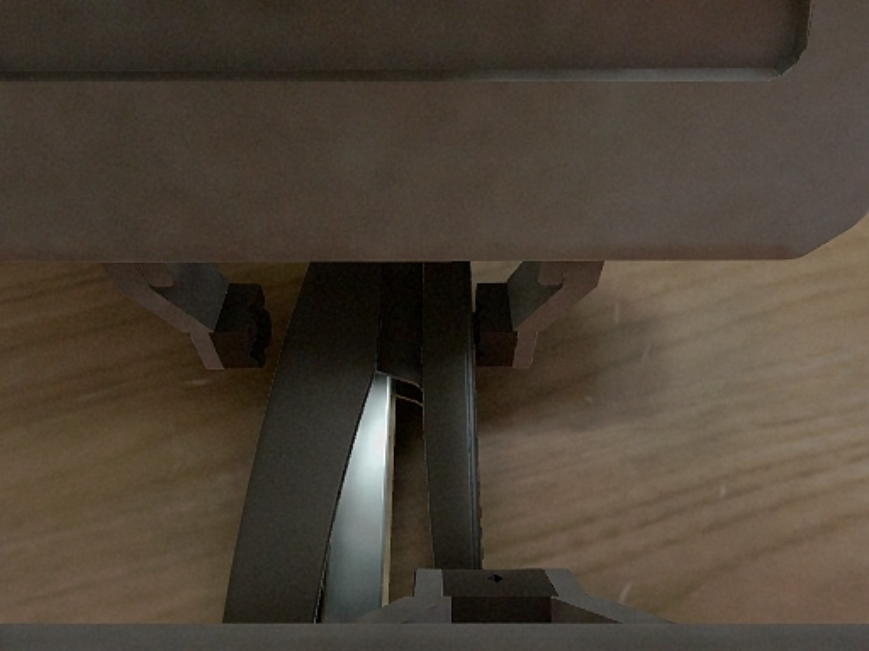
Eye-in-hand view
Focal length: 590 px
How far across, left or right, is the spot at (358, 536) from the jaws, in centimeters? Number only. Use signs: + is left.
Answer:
2.9
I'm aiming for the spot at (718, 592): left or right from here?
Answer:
right
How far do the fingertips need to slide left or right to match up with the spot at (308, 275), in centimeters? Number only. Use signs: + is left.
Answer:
4.5
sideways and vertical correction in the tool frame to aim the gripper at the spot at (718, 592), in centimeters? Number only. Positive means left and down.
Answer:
[-6.7, 1.4]
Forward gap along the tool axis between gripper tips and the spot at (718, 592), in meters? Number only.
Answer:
0.048
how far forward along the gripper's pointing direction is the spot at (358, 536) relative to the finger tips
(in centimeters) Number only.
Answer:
2.5
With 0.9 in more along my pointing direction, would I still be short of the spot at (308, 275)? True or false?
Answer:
True
